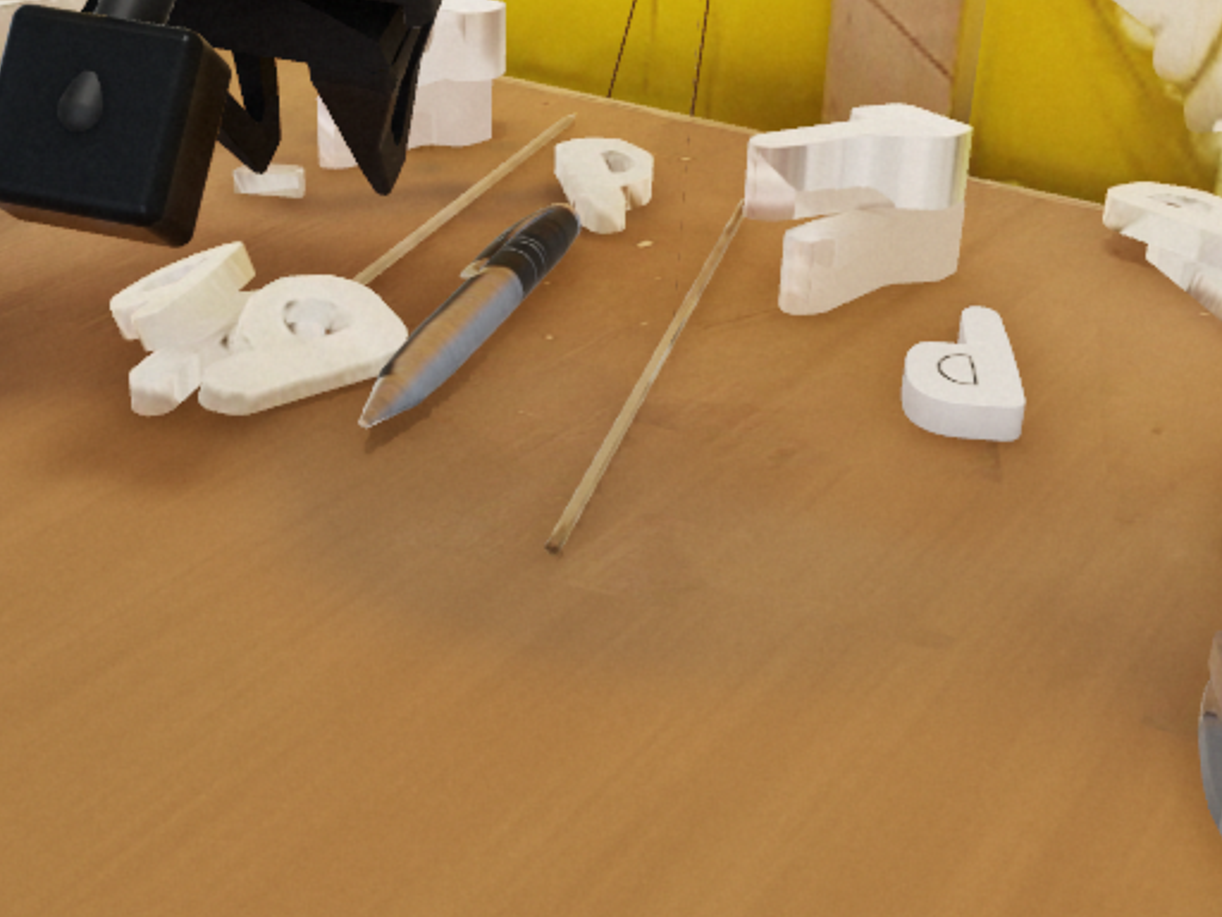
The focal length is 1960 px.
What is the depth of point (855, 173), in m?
0.554
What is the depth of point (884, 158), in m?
0.555
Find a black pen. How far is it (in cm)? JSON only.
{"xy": [418, 359], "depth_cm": 47.4}
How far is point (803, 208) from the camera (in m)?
0.551
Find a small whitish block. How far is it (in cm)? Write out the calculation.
Location: (289, 185)
Edge pixels: (234, 176), (303, 181)
Size in the image = √((303 - 234)² + (181 - 176)²) = 69 px
Real size ≈ 2.1 cm
Depth = focal length × real size / size in the image = 1960 × 2.1 / 69 = 59.7 cm
